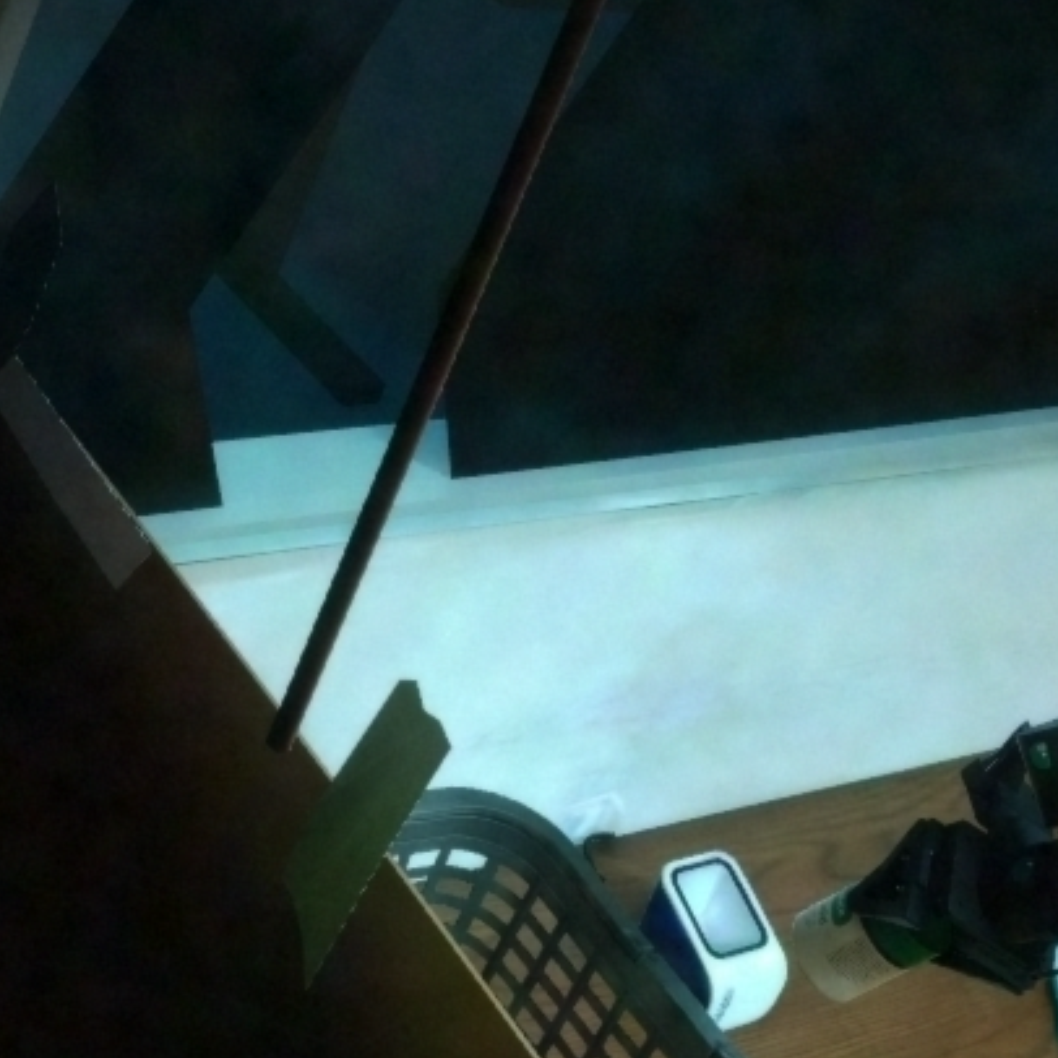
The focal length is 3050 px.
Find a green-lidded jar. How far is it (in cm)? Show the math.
Location: (840, 965)
Endpoints: (819, 902), (867, 990)
Size in pixels = sqrt((867 - 819)^2 + (990 - 902)^2) = 100 px
True size: about 6.4 cm
Depth = focal length * true size / size in pixels = 3050 * 6.4 / 100 = 195.2 cm
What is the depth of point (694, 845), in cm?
264.9
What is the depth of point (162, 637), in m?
1.579
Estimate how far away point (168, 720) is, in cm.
157.9
